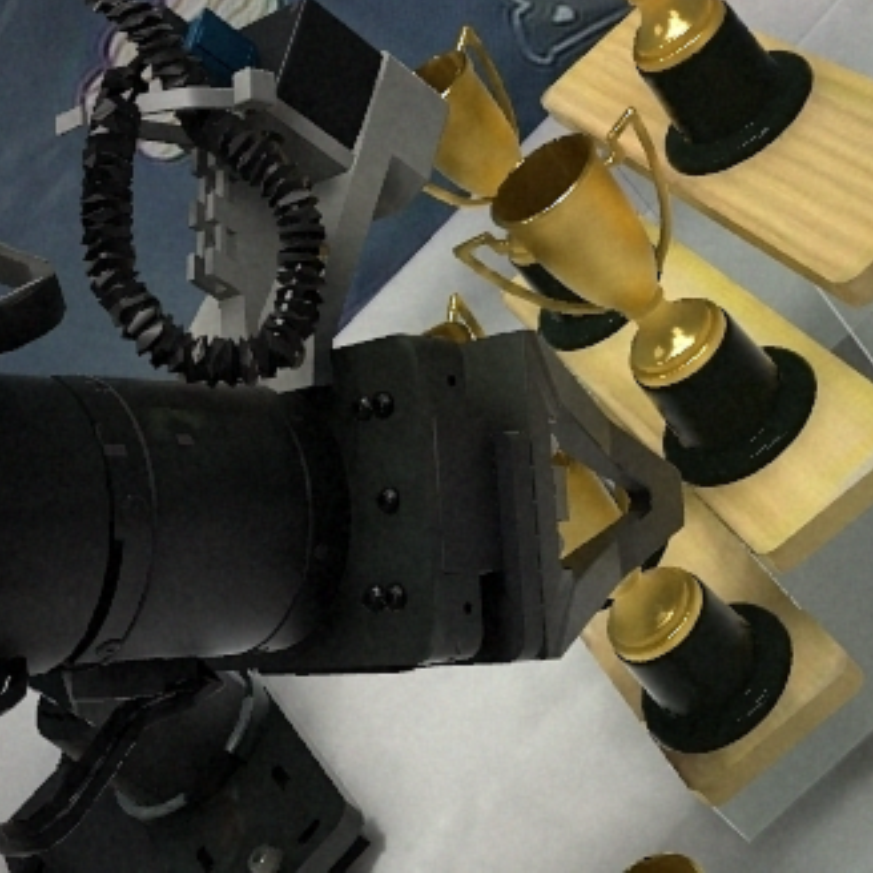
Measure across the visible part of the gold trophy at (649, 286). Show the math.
True size ≈ 10.3 cm
Endpoints: (521, 160), (798, 433)
Size in the image = sqrt((798 - 521)^2 + (433 - 160)^2) = 389 px
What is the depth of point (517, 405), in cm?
33.6
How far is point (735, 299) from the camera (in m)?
0.49
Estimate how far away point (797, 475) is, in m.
0.42
